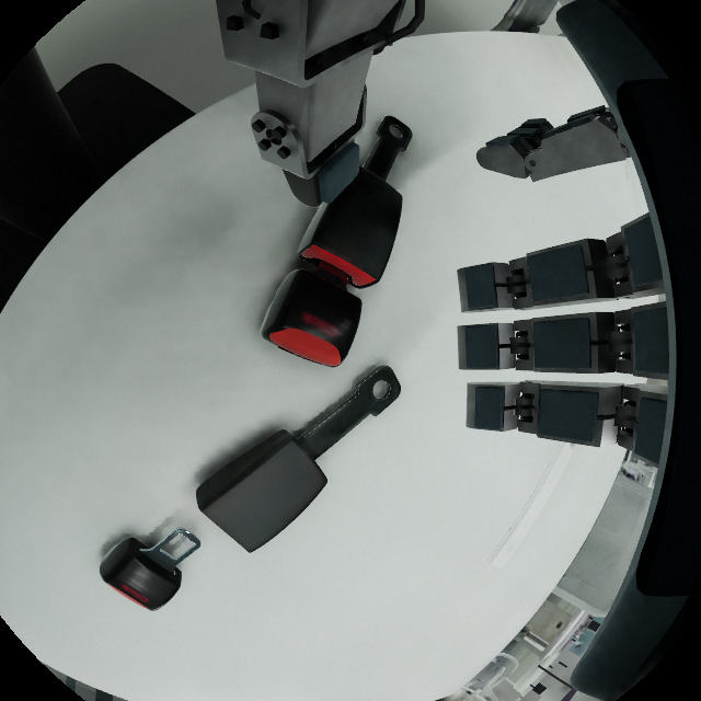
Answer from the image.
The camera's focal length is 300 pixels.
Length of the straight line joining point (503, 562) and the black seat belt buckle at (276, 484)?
Around 43 cm.
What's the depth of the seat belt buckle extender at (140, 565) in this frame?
The depth is 13 cm.
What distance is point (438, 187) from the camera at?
Depth: 23 cm.
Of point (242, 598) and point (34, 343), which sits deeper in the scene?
Point (242, 598) is further.
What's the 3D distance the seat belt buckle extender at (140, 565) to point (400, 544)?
Around 23 cm, point to point.
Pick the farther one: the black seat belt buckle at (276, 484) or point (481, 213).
Looks like point (481, 213).
